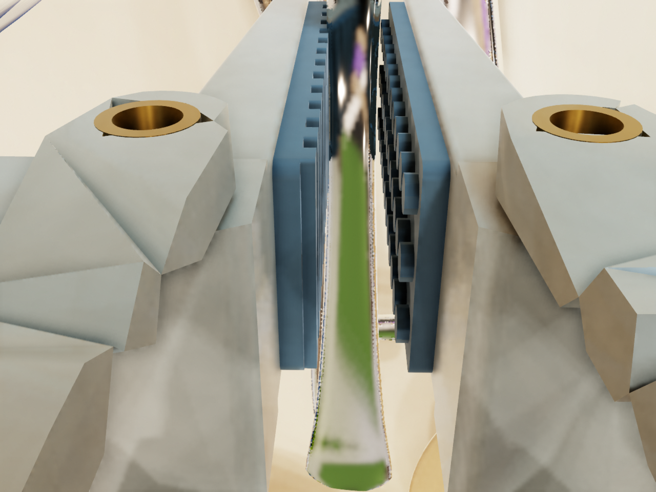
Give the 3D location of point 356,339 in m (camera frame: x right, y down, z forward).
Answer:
(0.005, 0.016, 0.126)

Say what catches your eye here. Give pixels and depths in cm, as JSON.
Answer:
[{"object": "steel fork", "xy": [347, 343], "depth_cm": 12.7}]

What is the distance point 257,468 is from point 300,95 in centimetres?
3.2

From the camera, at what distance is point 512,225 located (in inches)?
1.61

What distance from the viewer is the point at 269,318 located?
52 millimetres

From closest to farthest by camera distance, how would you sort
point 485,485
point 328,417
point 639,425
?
point 639,425 → point 485,485 → point 328,417

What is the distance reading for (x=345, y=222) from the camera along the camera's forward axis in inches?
4.15

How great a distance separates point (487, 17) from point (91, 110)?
114mm

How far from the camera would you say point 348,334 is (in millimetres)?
125

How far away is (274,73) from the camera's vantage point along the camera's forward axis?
0.068m

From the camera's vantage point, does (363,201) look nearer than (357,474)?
Yes

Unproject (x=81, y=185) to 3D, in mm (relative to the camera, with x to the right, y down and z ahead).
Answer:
(-12, -3, 35)

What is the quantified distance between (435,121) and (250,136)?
0.60 inches

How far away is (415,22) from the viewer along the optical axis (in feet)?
0.278

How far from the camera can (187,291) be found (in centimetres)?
4.2

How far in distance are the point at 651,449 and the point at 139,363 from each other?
0.030 metres

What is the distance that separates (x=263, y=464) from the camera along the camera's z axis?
0.050 m
